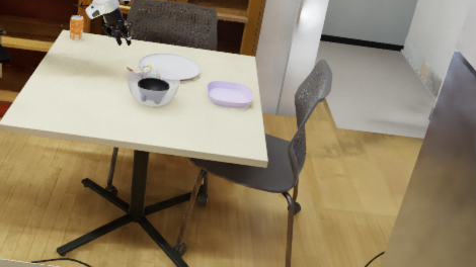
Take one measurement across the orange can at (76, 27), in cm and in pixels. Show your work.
Physical size ≈ 11.1 cm
Opposite edges: (76, 15), (76, 40)
Apparent size = 40 - 15 = 25 px
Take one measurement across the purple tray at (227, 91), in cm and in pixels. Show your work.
Physical size ≈ 18.0 cm
Opposite edges: (207, 94), (252, 94)
Apparent size = 252 - 207 = 45 px
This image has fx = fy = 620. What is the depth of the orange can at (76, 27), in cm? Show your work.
Depth = focal length * physical size / apparent size = 620 * 11.1 / 25 = 275.3 cm
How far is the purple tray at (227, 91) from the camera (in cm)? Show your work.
Depth = focal length * physical size / apparent size = 620 * 18.0 / 45 = 248.0 cm
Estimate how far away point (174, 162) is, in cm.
326.9
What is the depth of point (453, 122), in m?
2.058
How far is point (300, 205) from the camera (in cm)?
297.7
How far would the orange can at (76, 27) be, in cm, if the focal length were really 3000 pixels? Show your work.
Depth = focal length * physical size / apparent size = 3000 * 11.1 / 25 = 1332.0 cm
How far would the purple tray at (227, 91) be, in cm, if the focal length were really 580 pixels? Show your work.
Depth = focal length * physical size / apparent size = 580 * 18.0 / 45 = 232.0 cm
